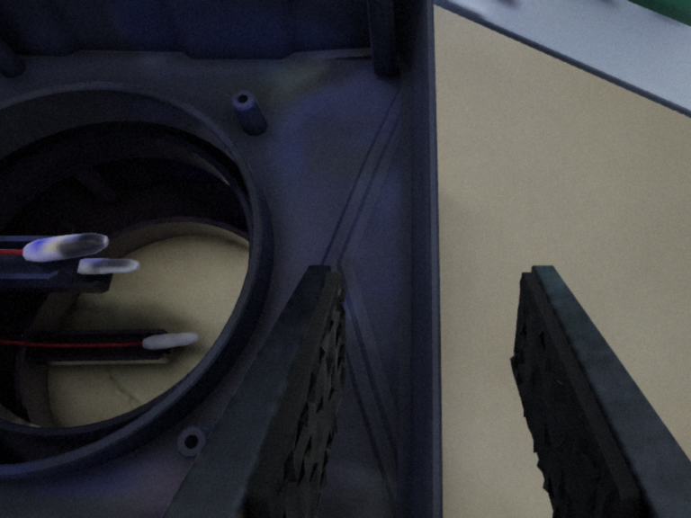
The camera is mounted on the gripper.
<question>Is point (68, 420) positioned less than 35 cm from the arm's fingertips?
1. Yes 2. No</question>
<answer>1</answer>
<question>Is point (360, 14) positioned less than 22 cm from the arm's fingertips?
1. Yes 2. No</question>
<answer>1</answer>
